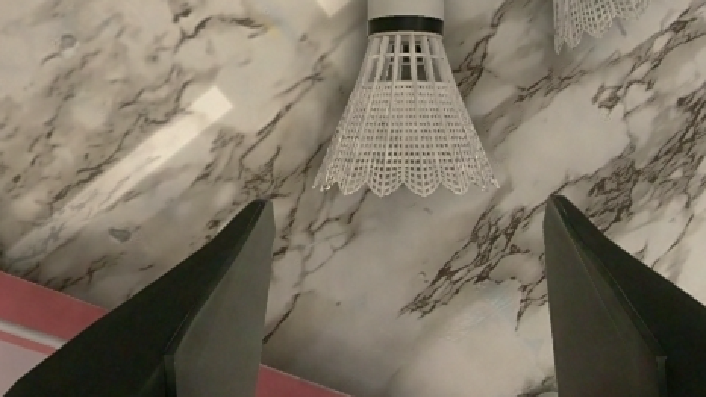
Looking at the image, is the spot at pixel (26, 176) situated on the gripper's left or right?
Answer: Left
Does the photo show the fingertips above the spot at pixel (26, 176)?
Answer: No
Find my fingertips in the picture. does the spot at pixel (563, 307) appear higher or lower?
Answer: Lower
